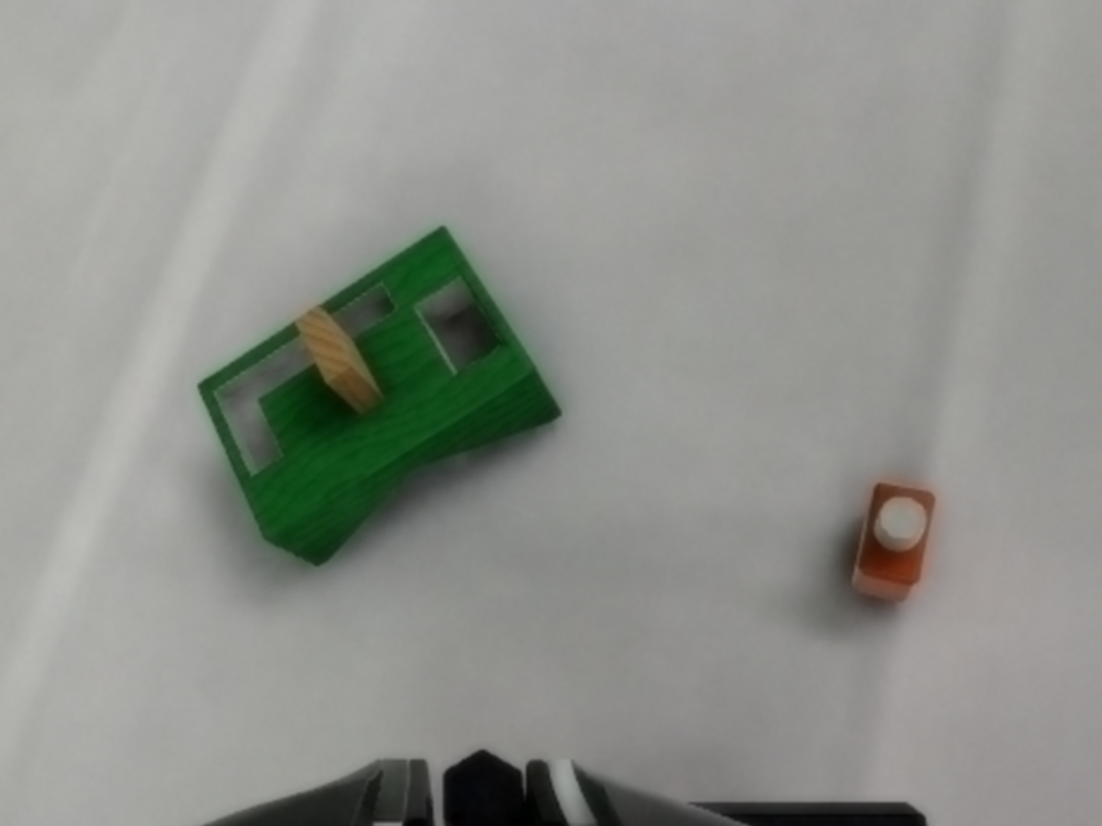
### Ignoring perspective, which is bigger, the bottle at (898, 505) or the green notched block at (460, 360)?
green notched block

### 30 millimetres: is the green notched block at (460, 360) wider than that? True or false?
True.

### Is it the green notched block at (460, 360) or the bottle at (898, 505) that's farther from the camera?
green notched block

